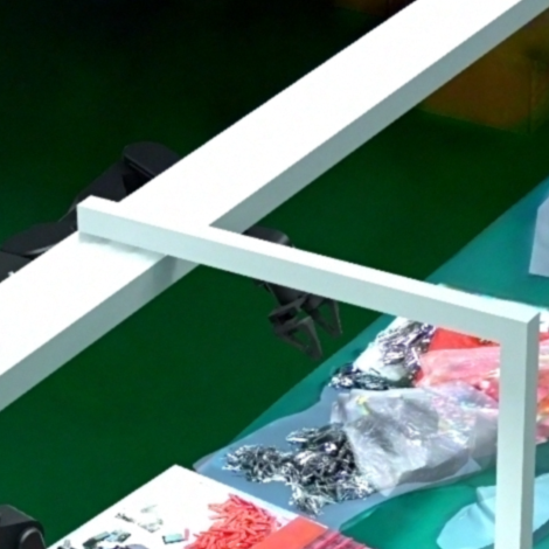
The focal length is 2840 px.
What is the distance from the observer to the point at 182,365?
6362mm

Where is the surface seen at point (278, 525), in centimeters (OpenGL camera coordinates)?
(0.6, -37.6, -425.8)

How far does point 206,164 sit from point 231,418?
2857 mm

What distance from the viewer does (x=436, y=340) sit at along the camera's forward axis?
4.693 metres

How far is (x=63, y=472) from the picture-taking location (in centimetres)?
595.6

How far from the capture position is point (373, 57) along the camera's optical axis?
359.9 centimetres

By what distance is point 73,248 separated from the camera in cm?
313.3

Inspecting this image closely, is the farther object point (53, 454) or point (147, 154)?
point (53, 454)

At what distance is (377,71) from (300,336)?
2.940 meters

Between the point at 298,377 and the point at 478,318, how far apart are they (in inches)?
133.30

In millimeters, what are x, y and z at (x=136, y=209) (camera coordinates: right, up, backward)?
(-153, 72, -3142)

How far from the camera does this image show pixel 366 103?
3.473 metres

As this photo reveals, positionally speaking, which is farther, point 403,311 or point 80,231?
point 80,231

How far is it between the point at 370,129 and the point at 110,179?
46.14 inches

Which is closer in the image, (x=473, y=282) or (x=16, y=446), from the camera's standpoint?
(x=473, y=282)

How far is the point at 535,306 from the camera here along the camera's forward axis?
16.096ft

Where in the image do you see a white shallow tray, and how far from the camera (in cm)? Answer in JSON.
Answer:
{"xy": [178, 480], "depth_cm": 438.1}

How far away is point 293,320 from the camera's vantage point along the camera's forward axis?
4438 millimetres
